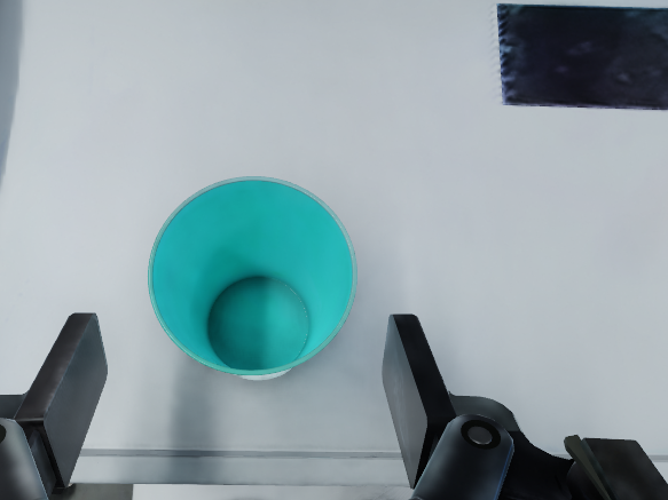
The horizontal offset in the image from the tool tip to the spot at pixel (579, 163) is twelve centimetres right.
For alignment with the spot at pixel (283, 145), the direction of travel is right.
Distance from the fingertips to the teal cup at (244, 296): four centimetres.
